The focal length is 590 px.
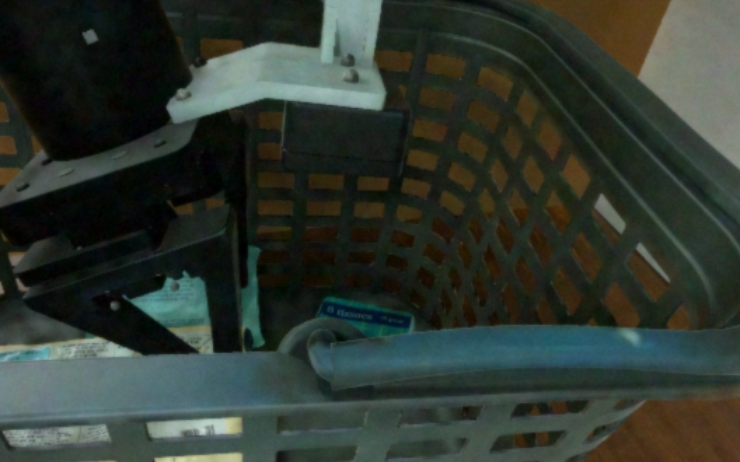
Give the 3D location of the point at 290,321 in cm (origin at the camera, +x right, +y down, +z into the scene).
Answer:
(-6.4, 7.3, 47.2)

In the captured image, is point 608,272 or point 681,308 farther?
point 681,308

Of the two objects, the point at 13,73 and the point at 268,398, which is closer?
the point at 268,398

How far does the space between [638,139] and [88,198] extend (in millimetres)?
217

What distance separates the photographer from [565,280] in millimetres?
602

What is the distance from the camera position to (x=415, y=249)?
459mm

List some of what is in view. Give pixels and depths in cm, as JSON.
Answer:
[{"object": "dark grey plastic basket", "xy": [418, 430], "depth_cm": 18.1}]

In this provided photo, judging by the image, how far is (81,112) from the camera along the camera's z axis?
17.8 cm

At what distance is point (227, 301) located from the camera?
19.9 centimetres

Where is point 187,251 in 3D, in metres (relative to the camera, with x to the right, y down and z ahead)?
(-0.056, 0.006, 0.178)

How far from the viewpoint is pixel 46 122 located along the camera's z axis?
7.14 inches

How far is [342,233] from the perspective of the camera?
1.483 ft

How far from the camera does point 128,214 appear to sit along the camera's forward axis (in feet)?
0.567

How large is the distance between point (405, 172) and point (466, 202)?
4.9cm

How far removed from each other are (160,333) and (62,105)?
8.5cm

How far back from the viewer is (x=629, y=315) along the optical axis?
22.61 inches

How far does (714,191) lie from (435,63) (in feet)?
1.196

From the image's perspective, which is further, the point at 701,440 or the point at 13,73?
the point at 701,440
